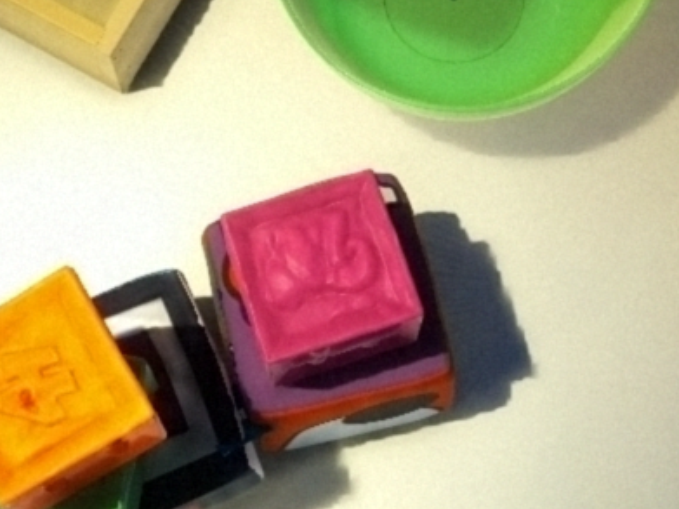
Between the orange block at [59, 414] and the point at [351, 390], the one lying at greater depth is the point at [351, 390].
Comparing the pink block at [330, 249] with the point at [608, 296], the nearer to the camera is the pink block at [330, 249].
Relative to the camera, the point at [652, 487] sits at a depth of 728 mm.
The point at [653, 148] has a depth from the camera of 757 mm.
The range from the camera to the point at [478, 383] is 736 mm.
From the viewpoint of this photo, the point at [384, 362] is 657 mm away.
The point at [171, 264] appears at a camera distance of 743 mm.
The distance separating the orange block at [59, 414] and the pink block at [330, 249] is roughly 114 mm.
